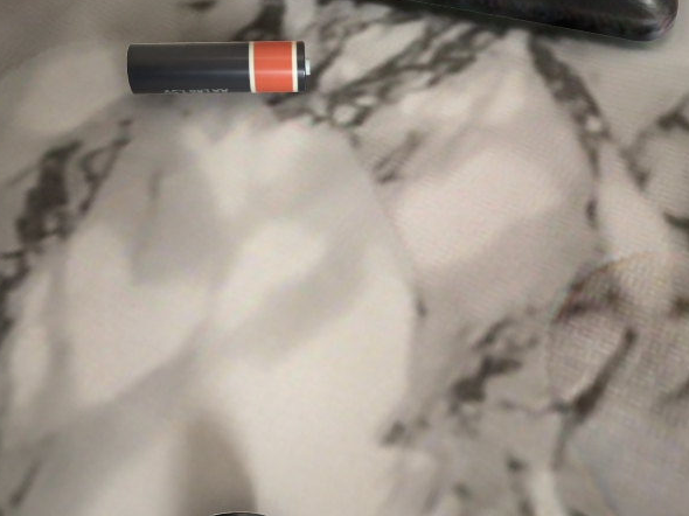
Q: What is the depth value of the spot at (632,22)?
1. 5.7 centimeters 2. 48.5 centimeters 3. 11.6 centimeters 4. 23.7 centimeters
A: 4.
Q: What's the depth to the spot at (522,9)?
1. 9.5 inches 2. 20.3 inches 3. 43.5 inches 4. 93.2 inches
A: 1.
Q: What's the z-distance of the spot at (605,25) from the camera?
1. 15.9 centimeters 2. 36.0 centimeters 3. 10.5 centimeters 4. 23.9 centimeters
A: 4.
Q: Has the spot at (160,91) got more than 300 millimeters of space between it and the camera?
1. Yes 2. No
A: 2.
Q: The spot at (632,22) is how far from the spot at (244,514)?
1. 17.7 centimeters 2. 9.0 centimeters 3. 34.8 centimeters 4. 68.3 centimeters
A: 1.
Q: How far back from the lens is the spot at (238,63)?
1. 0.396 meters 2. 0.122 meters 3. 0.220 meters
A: 3.
